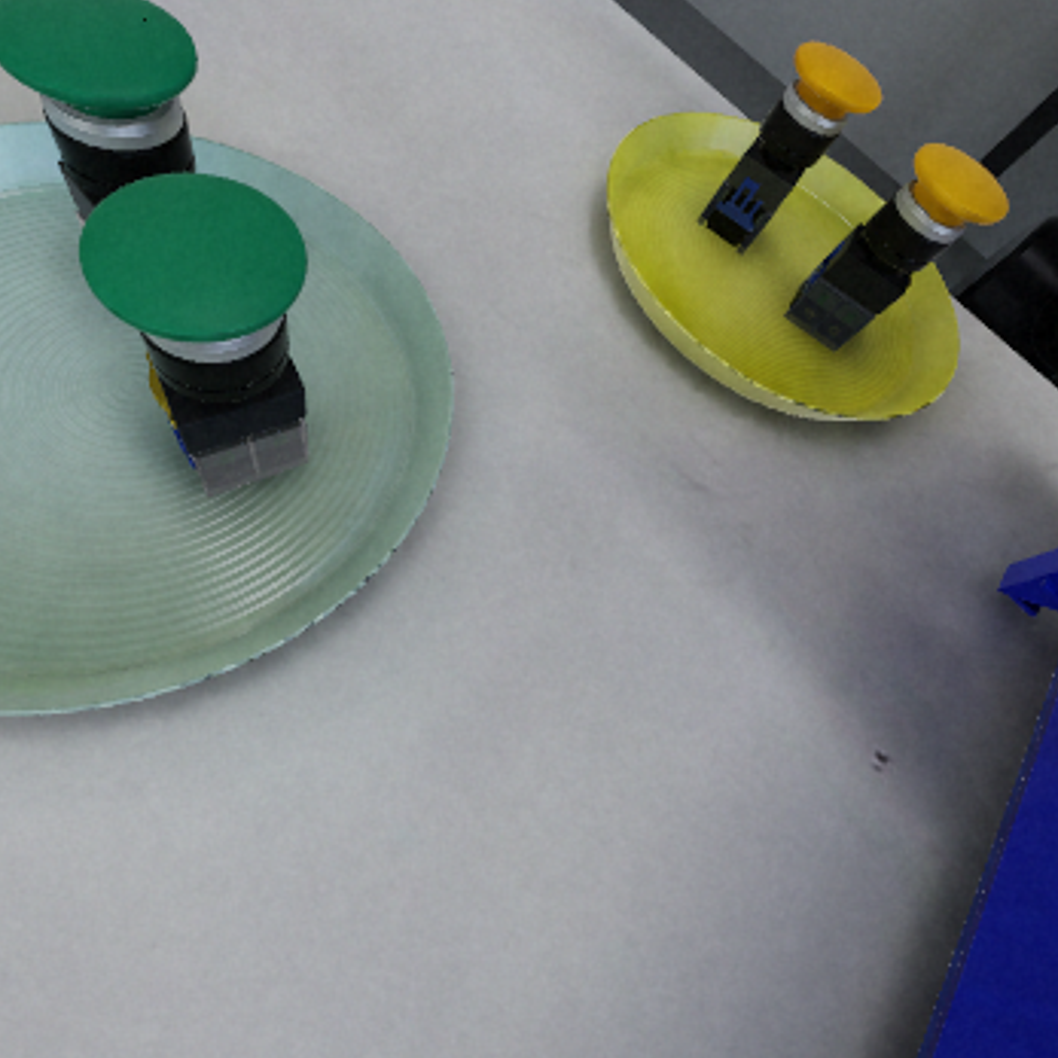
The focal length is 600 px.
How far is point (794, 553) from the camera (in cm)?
22.6
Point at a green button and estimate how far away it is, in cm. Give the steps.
Pixel: (74, 50)
Opposite edges: (42, 112), (188, 36)
Size in pixels = sqrt((188 - 42)^2 + (112 - 36)^2) = 165 px
Real size ≈ 3.7 cm
Depth = focal length * real size / size in pixels = 600 * 3.7 / 165 = 13.5 cm
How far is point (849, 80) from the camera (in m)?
0.230
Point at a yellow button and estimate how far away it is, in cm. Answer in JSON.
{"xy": [766, 187], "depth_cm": 26.5}
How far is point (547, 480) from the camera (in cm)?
20.9
